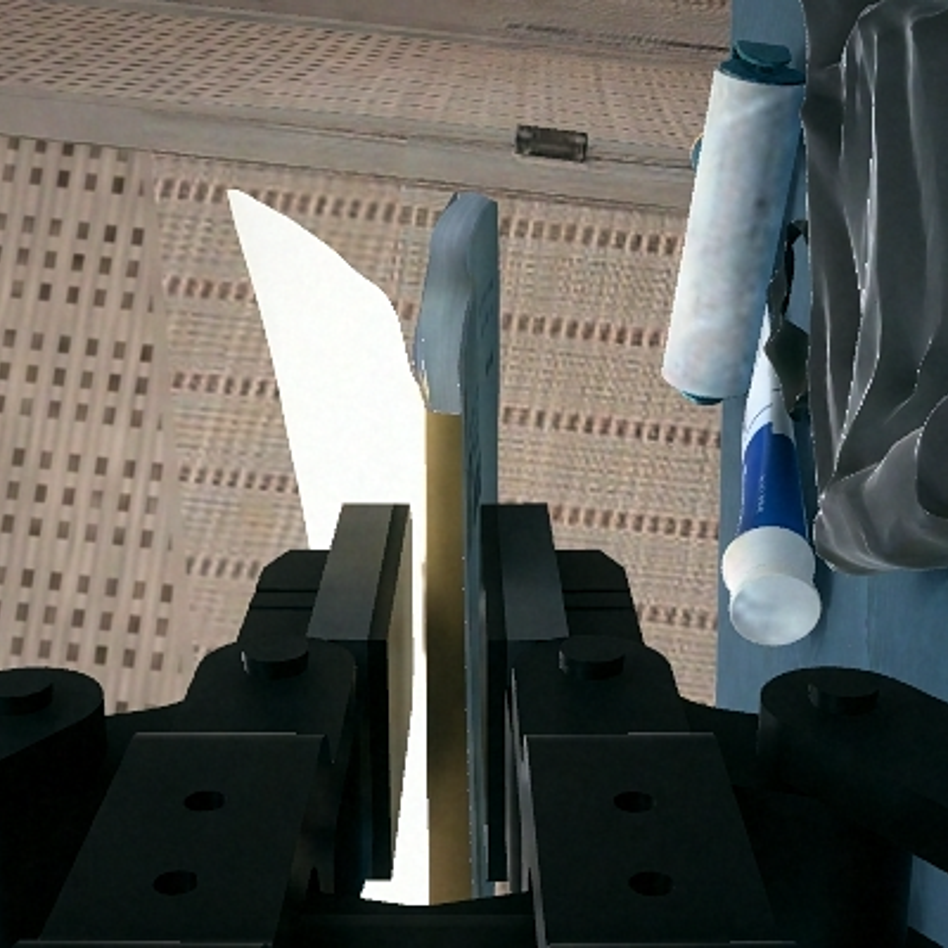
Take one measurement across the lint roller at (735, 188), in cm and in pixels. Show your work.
True size ~ 17.6 cm
Opposite edges: (693, 402), (765, 43)
Size in pixels = sqrt((765 - 693)**2 + (402 - 43)**2) = 366 px
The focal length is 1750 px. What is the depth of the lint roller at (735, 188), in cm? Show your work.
Depth = focal length * true size / size in pixels = 1750 * 17.6 / 366 = 84.2 cm
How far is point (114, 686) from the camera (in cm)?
105.3
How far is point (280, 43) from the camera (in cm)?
146.7
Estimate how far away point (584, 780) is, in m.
0.10
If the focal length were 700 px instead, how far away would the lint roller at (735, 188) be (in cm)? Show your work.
Depth = focal length * true size / size in pixels = 700 * 17.6 / 366 = 33.7 cm
